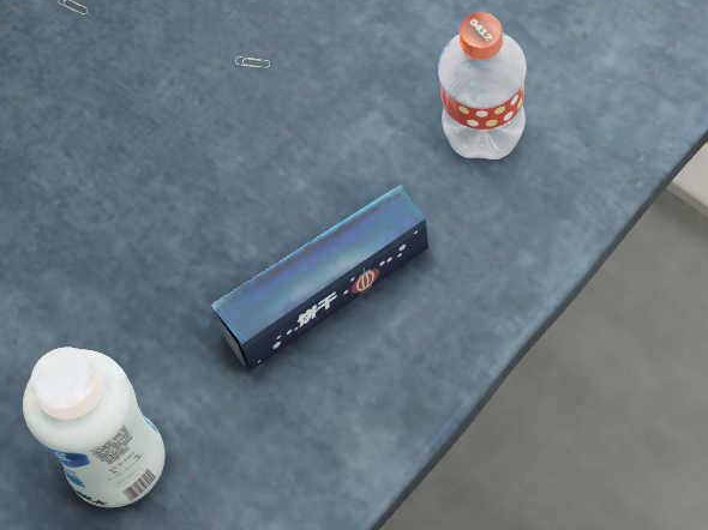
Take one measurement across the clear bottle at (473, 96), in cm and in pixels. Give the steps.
Actual size ≈ 6.0 cm
Endpoints: (441, 96), (524, 96)
Apparent size = 524 - 441 = 83 px
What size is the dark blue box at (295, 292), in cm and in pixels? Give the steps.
Actual size ≈ 16.8 cm
Endpoints: (226, 340), (417, 209)
Apparent size = sqrt((417 - 226)^2 + (340 - 209)^2) = 232 px
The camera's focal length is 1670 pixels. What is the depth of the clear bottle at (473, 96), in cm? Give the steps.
Depth = focal length * actual size / apparent size = 1670 * 6.0 / 83 = 120.7 cm
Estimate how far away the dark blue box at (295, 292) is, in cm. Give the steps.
Depth = focal length * actual size / apparent size = 1670 * 16.8 / 232 = 120.9 cm
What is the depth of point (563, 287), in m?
1.233
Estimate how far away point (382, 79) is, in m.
1.309
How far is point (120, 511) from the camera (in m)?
1.150
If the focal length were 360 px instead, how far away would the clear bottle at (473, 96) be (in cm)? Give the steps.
Depth = focal length * actual size / apparent size = 360 * 6.0 / 83 = 26.0 cm
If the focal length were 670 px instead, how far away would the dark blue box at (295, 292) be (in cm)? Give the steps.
Depth = focal length * actual size / apparent size = 670 * 16.8 / 232 = 48.5 cm
